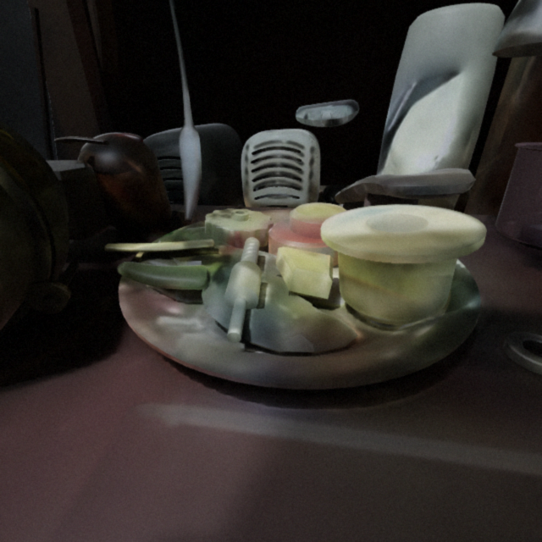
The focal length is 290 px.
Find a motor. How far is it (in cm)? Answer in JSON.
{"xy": [32, 232], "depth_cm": 10.4}
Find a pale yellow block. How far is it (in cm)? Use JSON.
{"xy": [302, 271], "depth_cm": 13.0}
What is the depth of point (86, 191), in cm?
16.9
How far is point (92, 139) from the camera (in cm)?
17.3
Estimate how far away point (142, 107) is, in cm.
37.6
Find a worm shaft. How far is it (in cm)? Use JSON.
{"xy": [246, 290], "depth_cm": 11.6}
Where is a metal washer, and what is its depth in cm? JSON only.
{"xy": [524, 342], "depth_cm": 11.6}
